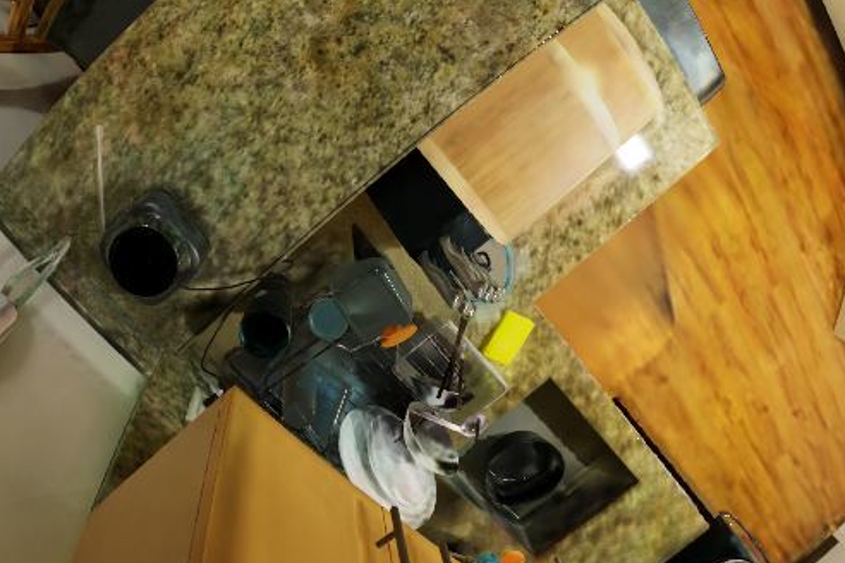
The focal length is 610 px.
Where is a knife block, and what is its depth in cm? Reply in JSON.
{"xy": [411, 203], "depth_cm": 106.6}
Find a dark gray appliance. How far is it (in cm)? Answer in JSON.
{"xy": [150, 263], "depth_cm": 92.4}
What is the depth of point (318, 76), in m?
0.990
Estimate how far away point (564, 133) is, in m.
1.211
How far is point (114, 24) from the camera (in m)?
1.141
